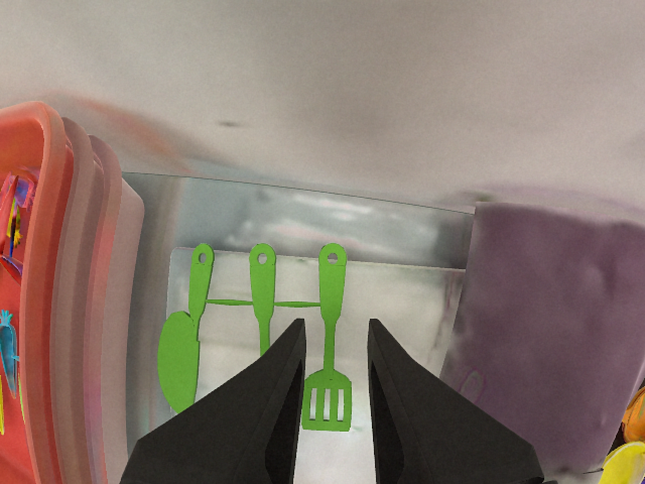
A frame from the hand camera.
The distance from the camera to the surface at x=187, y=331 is 124 mm.
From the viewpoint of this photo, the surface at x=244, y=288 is 128 mm away.
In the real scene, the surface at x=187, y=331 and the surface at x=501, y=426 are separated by 119 mm, point to point.
